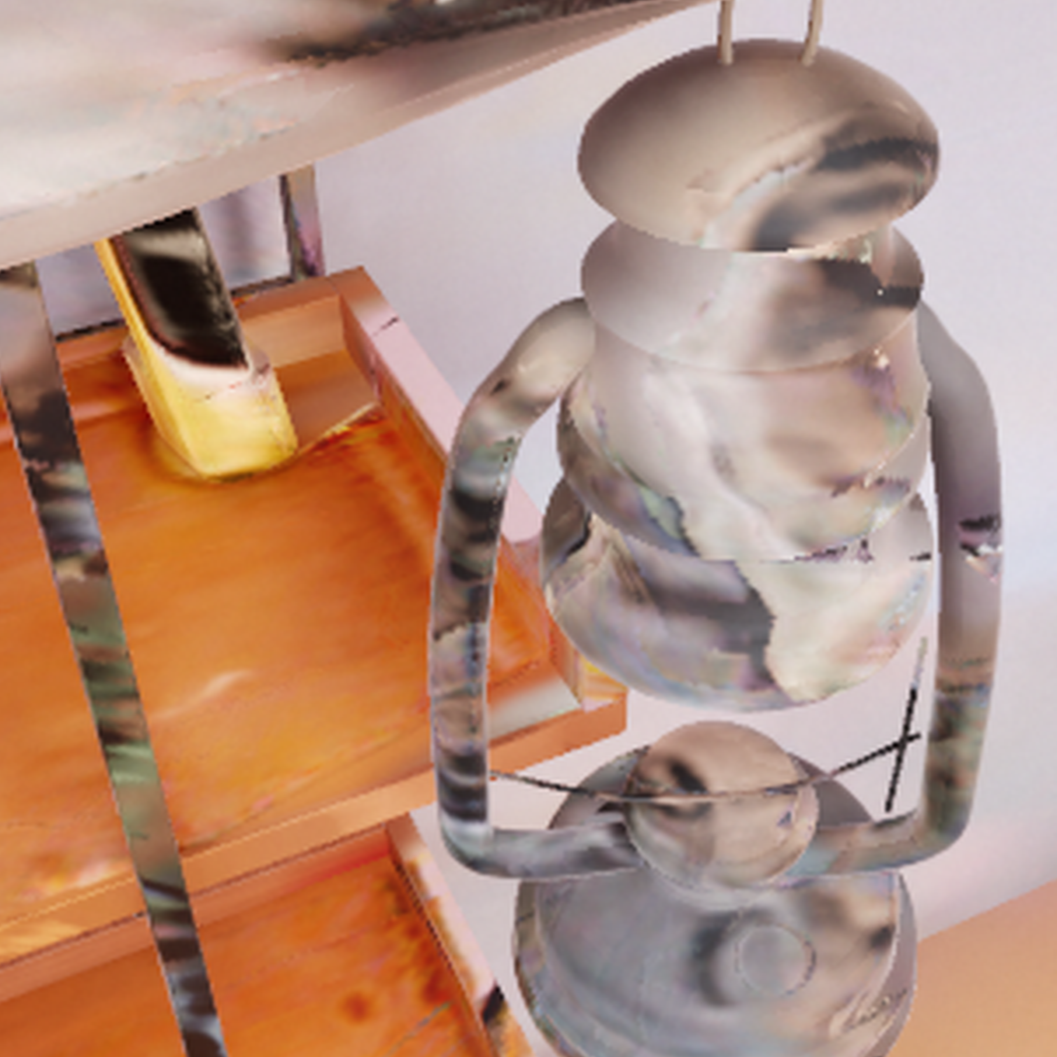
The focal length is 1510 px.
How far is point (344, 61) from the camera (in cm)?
22.2
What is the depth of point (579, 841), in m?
0.489
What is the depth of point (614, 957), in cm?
47.9
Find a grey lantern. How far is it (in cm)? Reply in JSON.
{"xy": [768, 474], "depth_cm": 33.1}
